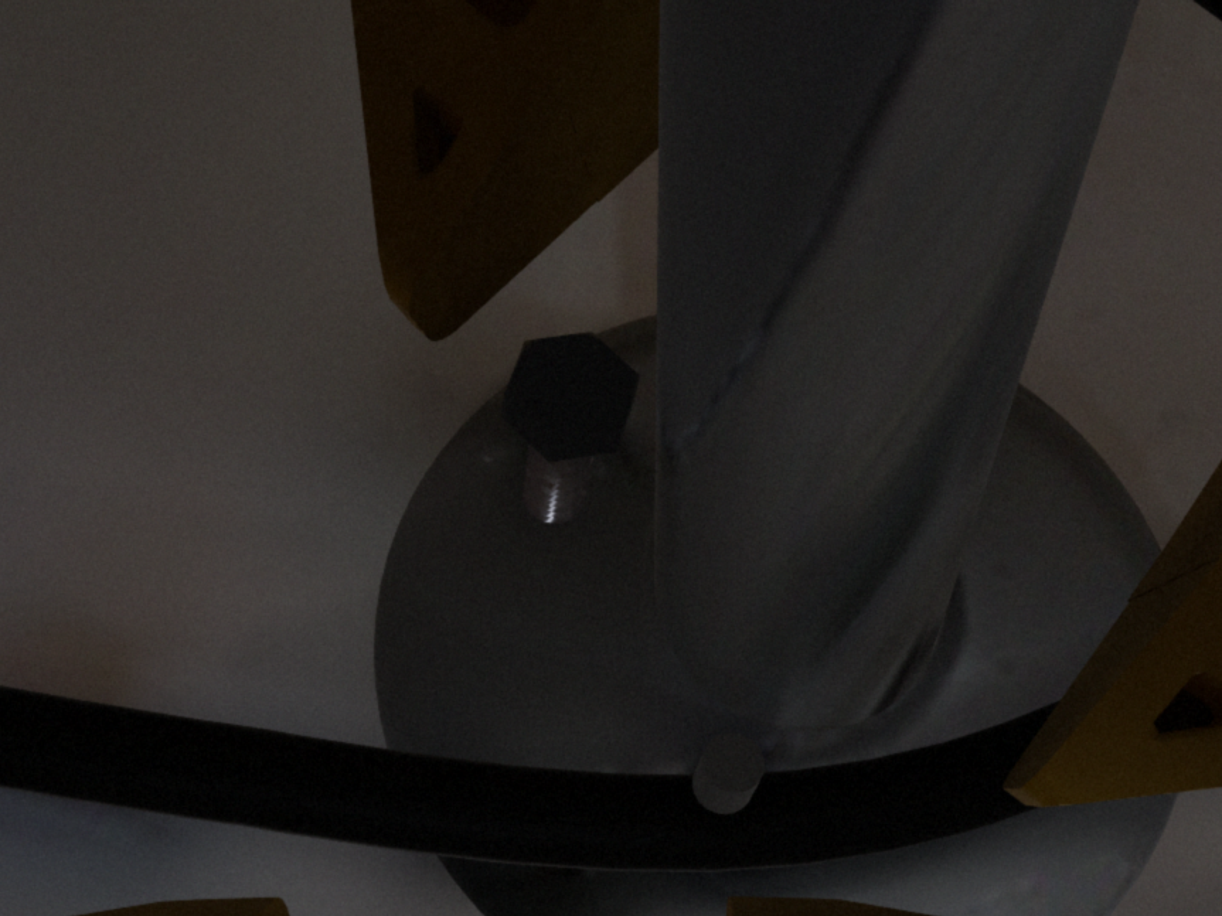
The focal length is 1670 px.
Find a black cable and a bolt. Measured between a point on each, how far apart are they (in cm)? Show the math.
Black cable: pixel (552, 827), depth ~ 13.1 cm
Bolt: pixel (584, 405), depth ~ 13.8 cm
Offset across the image ~ 3.4 cm
Depth offset = 13.8 - 13.1 = 0.7 cm
Distance = sqrt(offset across the image**2 + depth offset**2) = sqrt(3.4**2 + 0.7**2) = 3.5 cm
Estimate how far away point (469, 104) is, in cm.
12.5
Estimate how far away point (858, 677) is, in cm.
13.5
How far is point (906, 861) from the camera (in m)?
0.14
